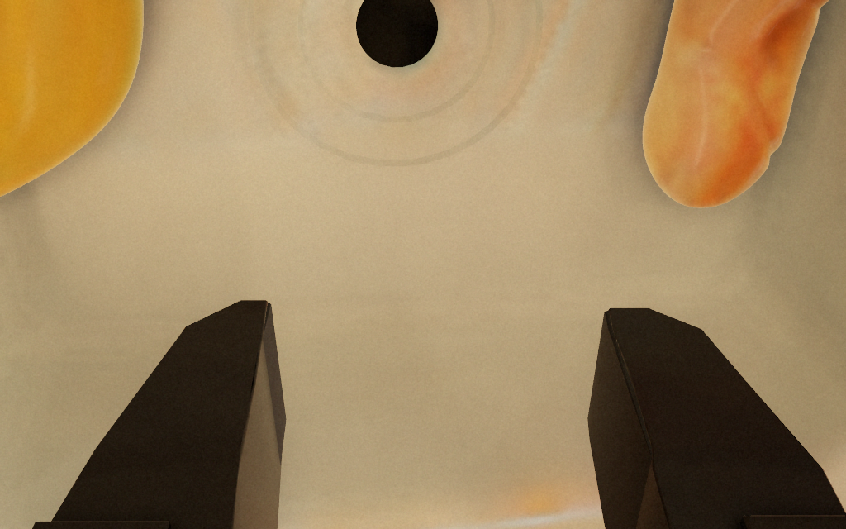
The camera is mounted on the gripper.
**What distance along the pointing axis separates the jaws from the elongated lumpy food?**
about 7.0 cm

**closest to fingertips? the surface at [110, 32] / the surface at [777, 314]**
the surface at [110, 32]

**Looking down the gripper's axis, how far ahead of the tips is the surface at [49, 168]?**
about 5.3 cm

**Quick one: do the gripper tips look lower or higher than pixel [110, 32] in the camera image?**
lower

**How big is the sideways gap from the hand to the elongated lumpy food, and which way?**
5.6 cm right

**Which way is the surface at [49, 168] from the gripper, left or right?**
left

